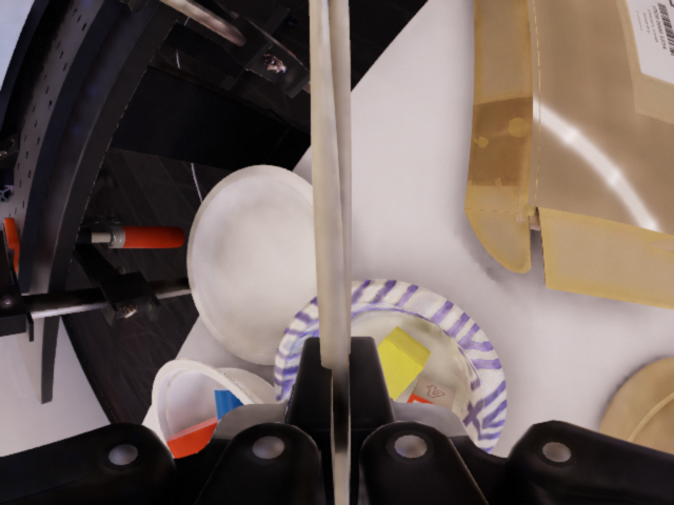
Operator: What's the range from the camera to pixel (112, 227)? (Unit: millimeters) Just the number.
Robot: 249
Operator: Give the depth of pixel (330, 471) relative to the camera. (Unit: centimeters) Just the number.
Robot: 4.4
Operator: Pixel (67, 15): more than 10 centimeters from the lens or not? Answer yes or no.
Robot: yes
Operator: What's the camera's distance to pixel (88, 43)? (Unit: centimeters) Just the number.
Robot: 11.8
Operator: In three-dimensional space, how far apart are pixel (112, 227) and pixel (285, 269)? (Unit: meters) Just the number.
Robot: 0.166
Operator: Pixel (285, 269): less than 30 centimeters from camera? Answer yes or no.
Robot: yes
